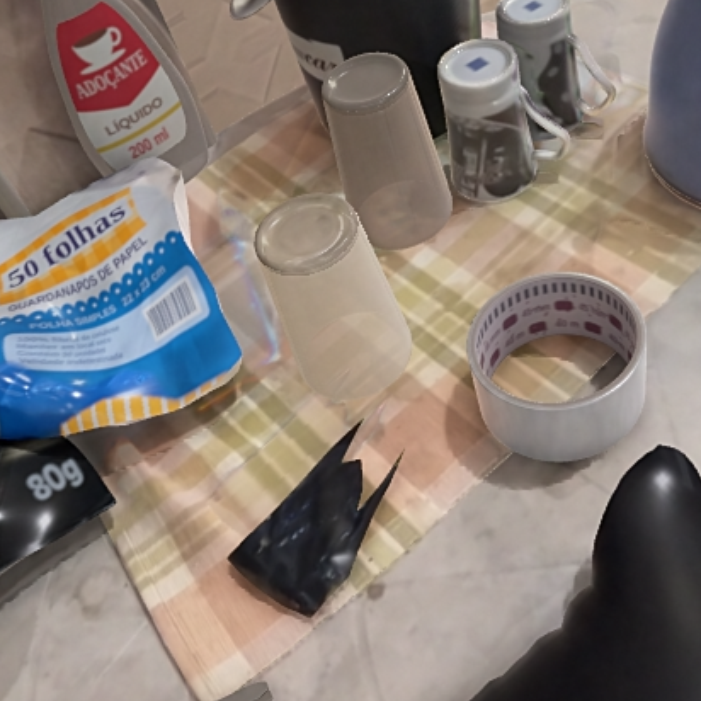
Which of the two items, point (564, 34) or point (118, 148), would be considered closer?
point (564, 34)

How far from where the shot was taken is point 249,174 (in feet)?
2.120

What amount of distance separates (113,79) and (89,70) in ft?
0.051

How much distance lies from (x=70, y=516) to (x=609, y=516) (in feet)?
0.929

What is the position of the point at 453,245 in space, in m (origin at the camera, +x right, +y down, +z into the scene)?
(0.065, -0.065, 0.548)

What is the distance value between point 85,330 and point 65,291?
0.031 m

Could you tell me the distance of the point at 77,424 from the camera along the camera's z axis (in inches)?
18.88

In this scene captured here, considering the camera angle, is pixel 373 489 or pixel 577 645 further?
pixel 373 489

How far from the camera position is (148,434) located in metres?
0.516

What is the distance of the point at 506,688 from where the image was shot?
33.7 centimetres

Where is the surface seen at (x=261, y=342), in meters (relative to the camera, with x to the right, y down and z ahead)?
(-0.054, -0.004, 0.538)

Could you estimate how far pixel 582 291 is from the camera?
1.471ft

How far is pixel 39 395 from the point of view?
47.0 centimetres

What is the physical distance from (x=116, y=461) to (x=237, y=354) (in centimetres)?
9.7

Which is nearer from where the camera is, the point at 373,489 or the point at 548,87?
the point at 373,489

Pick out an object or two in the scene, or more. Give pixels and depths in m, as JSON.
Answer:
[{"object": "translucent beige cup", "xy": [356, 312], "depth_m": 0.447}, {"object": "packing tape roll", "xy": [524, 320], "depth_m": 0.470}, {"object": "jagged black plastic scrap", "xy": [307, 548], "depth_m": 0.428}]

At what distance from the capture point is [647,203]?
52.8 cm

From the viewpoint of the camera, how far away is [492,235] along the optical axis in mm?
545
